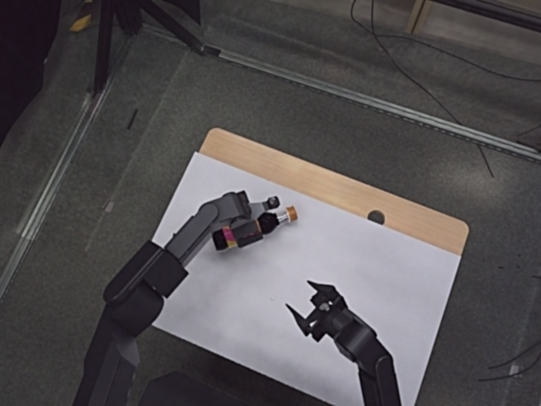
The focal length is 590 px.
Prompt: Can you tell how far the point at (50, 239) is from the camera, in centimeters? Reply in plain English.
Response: Looking through the camera, the point at (50, 239) is about 231 centimeters away.

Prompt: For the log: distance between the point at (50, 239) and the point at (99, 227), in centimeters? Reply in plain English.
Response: The distance separating the point at (50, 239) and the point at (99, 227) is roughly 19 centimeters.

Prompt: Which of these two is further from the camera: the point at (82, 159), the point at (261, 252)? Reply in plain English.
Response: Of the point at (82, 159) and the point at (261, 252), the one farther from the camera is the point at (82, 159).

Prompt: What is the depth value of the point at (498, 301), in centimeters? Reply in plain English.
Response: In this image, the depth of the point at (498, 301) is roughly 224 centimeters.

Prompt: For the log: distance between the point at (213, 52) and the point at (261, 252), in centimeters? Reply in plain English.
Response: distance from the point at (213, 52) to the point at (261, 252) is roughly 121 centimeters

